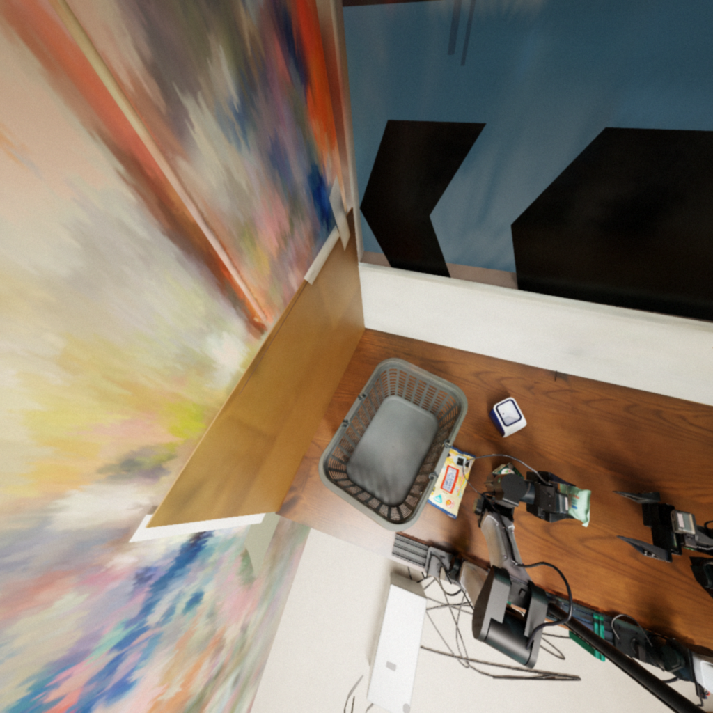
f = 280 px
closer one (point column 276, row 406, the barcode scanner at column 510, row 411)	point column 276, row 406
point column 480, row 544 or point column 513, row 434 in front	point column 480, row 544
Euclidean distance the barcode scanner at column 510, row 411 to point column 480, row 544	450 mm
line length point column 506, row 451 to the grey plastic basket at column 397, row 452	392 mm
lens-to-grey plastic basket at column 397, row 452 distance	1009 mm
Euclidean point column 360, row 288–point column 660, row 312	902 mm
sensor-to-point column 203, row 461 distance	521 mm
